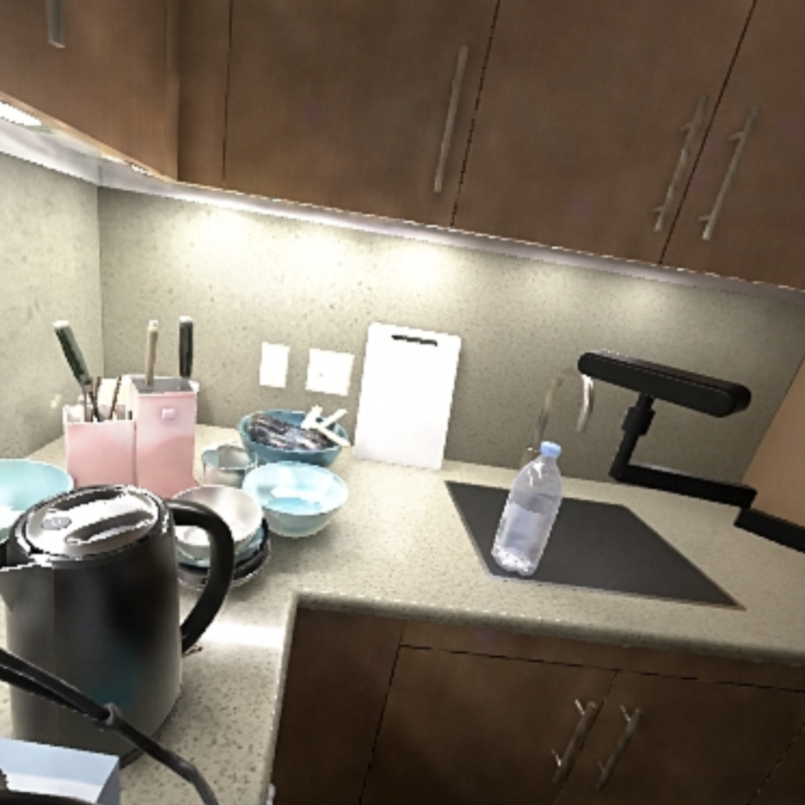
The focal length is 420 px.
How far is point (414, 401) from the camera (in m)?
1.158
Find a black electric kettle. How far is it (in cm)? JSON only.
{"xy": [83, 594], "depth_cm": 33.2}
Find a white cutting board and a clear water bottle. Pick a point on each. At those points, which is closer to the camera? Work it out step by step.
White cutting board: at (427, 384), depth ≈ 115.4 cm
Clear water bottle: at (531, 516), depth ≈ 75.3 cm
Comparison: 75.3 < 115.4
Answer: clear water bottle
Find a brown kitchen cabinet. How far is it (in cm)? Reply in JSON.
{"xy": [680, 736], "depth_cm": 82.5}
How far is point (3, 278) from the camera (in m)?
0.780
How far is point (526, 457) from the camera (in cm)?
118.9
